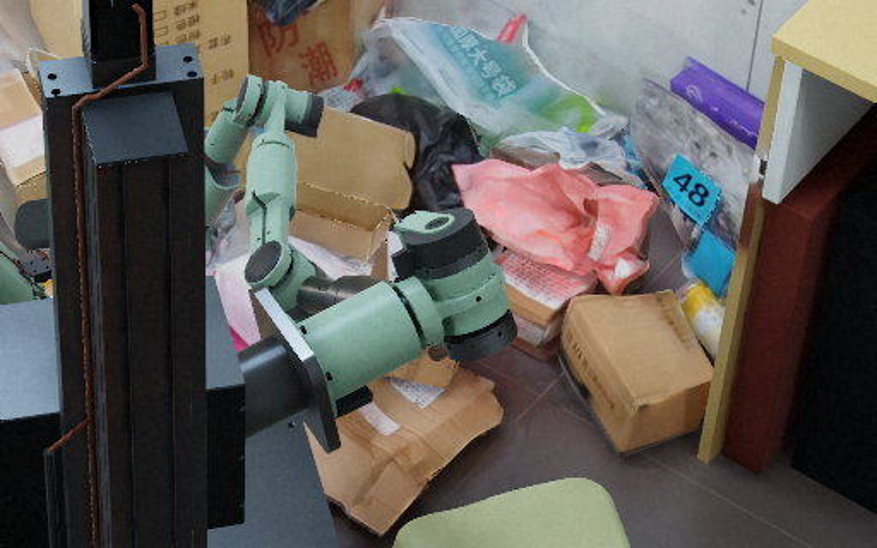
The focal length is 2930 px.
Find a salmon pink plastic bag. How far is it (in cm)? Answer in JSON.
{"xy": [559, 223], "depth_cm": 410.8}
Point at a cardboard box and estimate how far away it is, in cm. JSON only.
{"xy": [638, 374], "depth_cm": 396.6}
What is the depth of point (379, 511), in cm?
388.4
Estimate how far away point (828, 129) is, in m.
3.667
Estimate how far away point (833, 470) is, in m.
3.949
